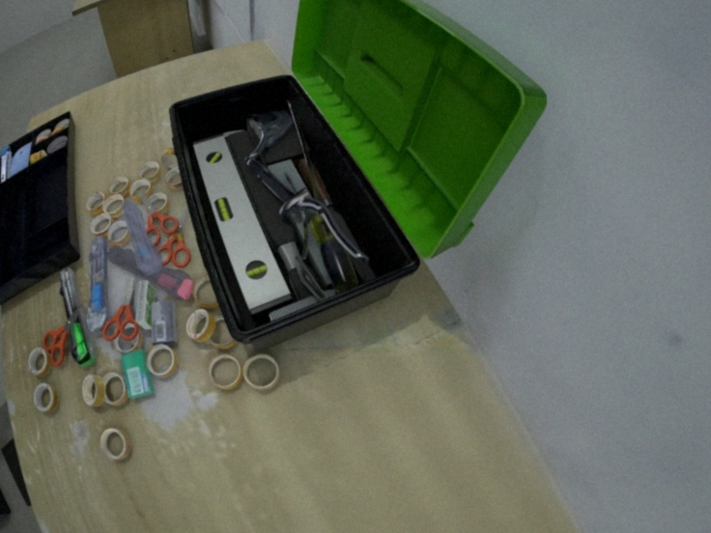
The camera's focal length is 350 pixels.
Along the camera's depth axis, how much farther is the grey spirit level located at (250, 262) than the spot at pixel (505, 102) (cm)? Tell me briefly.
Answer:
About 16.2 cm.
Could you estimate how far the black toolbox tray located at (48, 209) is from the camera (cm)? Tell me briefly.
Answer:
I'd say 40.5 cm.
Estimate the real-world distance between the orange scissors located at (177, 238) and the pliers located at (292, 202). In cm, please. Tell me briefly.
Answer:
Approximately 16.3 cm.
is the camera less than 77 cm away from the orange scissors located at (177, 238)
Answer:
Yes.
